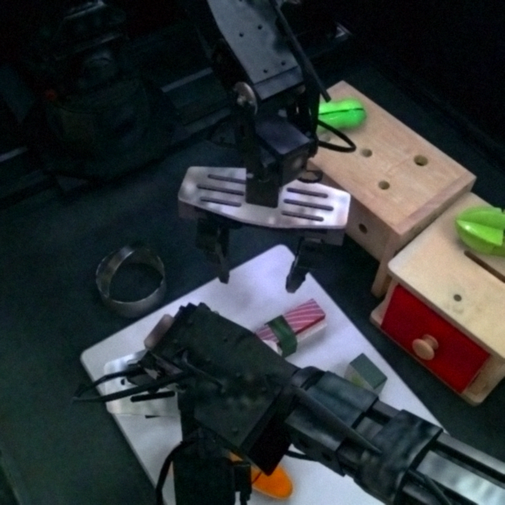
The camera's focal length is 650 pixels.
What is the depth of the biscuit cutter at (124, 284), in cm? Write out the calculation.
Actual size ≈ 8.0 cm
Edge pixels: (101, 297), (163, 265)
Apparent size = √((163 - 101)² + (297 - 265)²) = 70 px
Depth = focal length · actual size / apparent size = 650 · 8.0 / 70 = 74.3 cm
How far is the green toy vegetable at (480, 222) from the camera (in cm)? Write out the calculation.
Actual size ≈ 4.7 cm
Edge pixels: (480, 206), (480, 252)
Apparent size = 252 - 206 = 46 px
Depth = focal length · actual size / apparent size = 650 · 4.7 / 46 = 66.4 cm
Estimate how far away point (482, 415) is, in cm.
68.7
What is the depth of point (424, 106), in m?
0.952
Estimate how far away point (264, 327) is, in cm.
69.5
